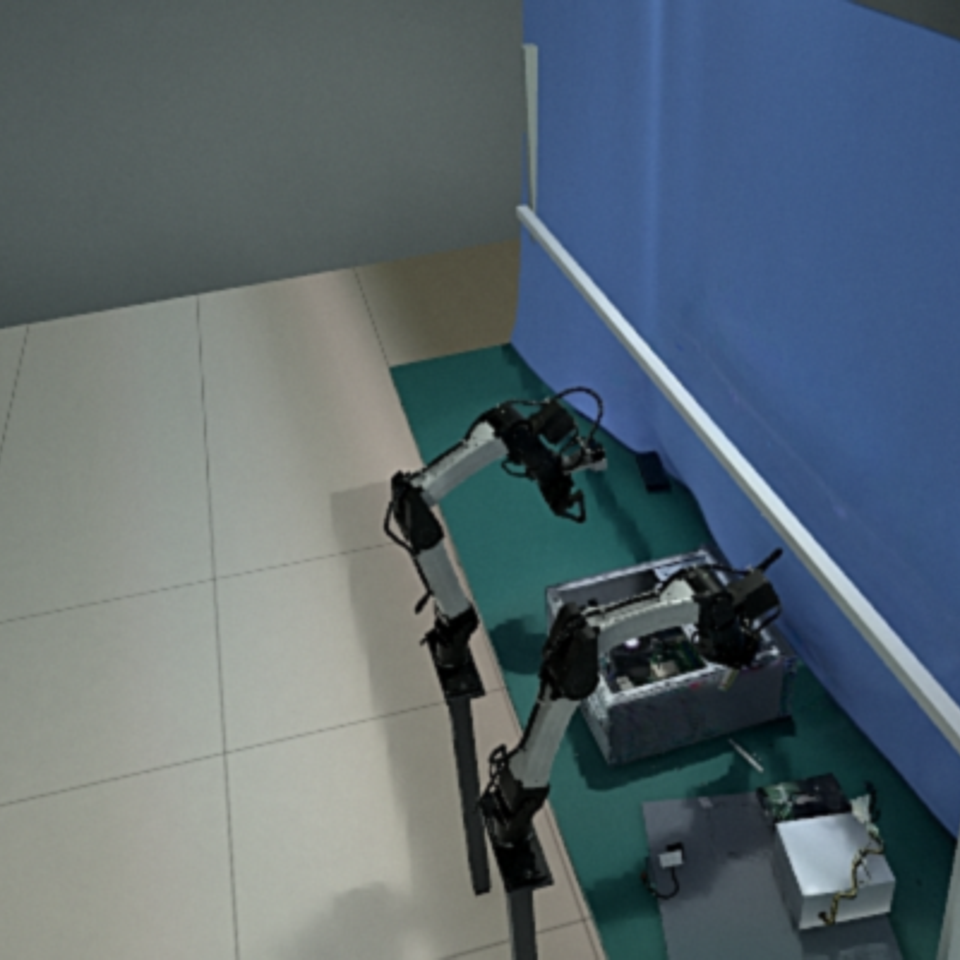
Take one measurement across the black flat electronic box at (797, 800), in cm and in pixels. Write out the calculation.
True span ≈ 14.9 cm
Endpoints: (763, 809), (842, 789)
Apparent span = √((842 - 763)² + (809 - 789)²) = 81 px
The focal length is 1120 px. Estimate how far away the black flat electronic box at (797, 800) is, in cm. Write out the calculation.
Depth = focal length · true span / apparent span = 1120 · 14.9 / 81 = 206.0 cm
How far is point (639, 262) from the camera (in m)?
2.667
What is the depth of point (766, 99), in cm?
197.1
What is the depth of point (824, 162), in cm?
183.4
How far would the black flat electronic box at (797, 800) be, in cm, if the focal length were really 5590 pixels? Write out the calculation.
Depth = focal length · true span / apparent span = 5590 · 14.9 / 81 = 1028.3 cm
